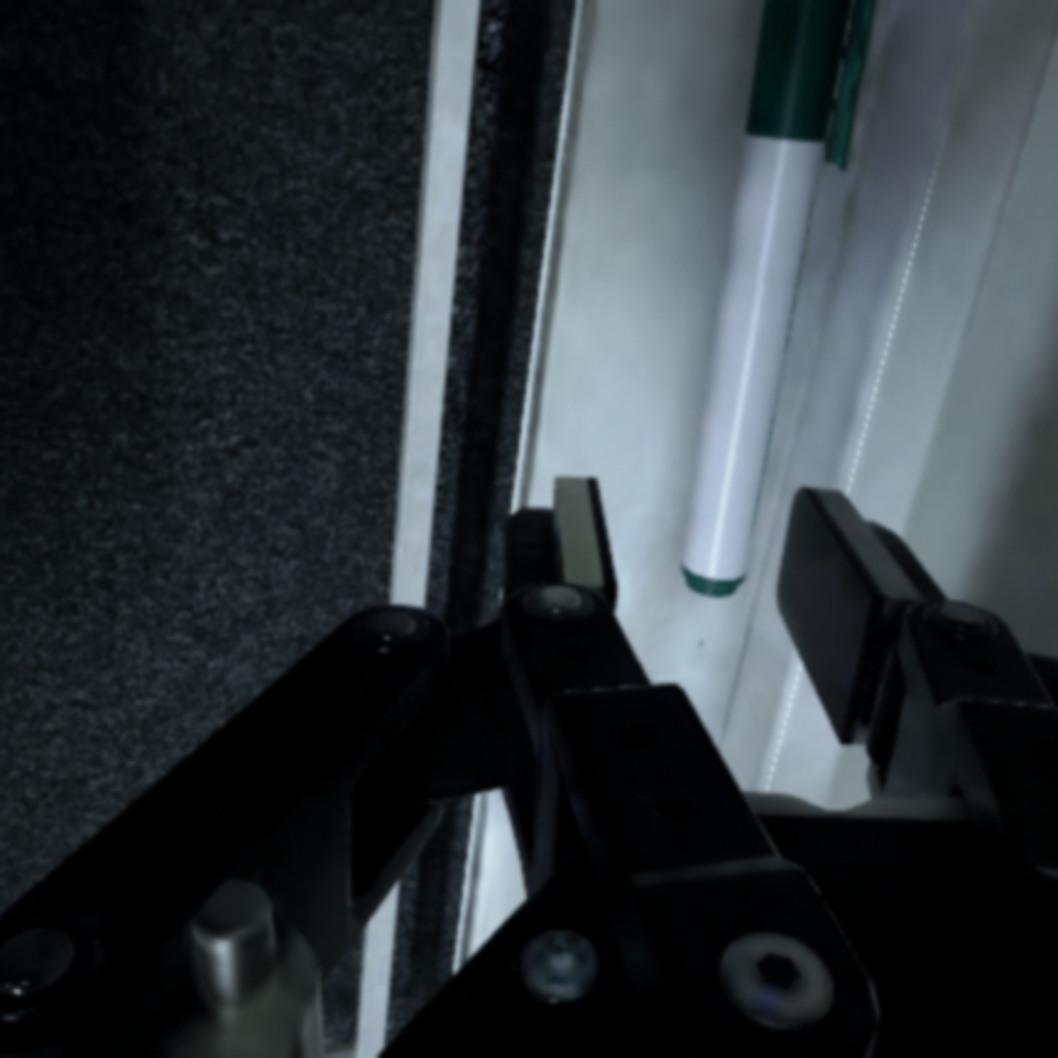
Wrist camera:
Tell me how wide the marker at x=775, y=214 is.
1.7 centimetres
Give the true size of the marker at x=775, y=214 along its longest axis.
10.8 centimetres
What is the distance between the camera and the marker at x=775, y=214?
21.3 centimetres
